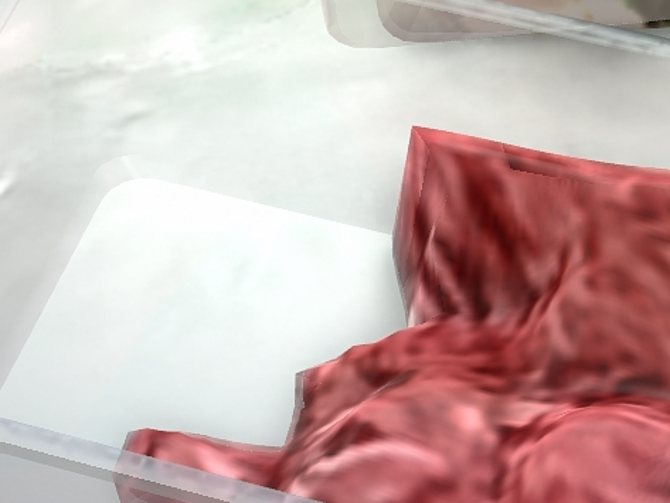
1. Tell me if the point at (640,408) is nearer to the camera than 89 centimeters. Reply YES or NO.
YES
2. What is the Euclidean distance between the point at (510,466) and the point at (500,332)? Round it.
4 centimeters
3. What is the true 3D distance from the point at (640,408) to the point at (370,455)? Round it.
5 centimeters
4. distance the point at (611,498) and the point at (547,328)
Round it.
5 centimeters
5. Under 30 centimeters from the camera, the point at (370,455)? Reply YES or NO.
NO
